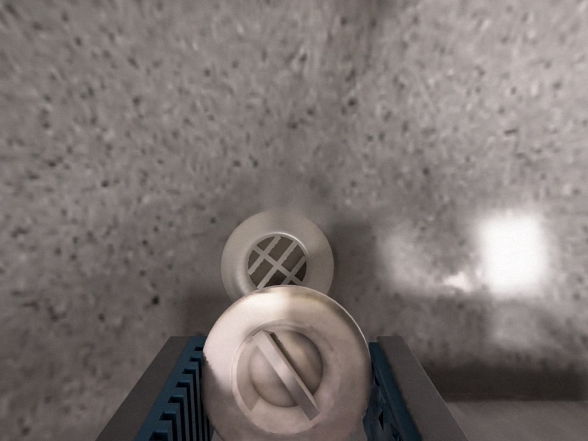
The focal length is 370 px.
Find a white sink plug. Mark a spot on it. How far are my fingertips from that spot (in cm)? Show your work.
Where the fingertips would meet: pixel (286, 385), depth ≈ 8.4 cm
White sink plug: pixel (261, 368), depth ≈ 8.1 cm
Ahead = object depth - fingertip depth = 8.1 - 8.4 = -0.3 cm
Right of the fingertips ≈ -0.5 cm
Down from the fingertips ≈ -0.5 cm
Distance = √(ahead² + right² + down²) = √((-0.3)² + (-0.5)² + (-0.5)²) = 0.8 cm
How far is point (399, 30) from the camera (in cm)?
17.1
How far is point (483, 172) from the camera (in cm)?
18.1
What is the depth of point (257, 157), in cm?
19.2
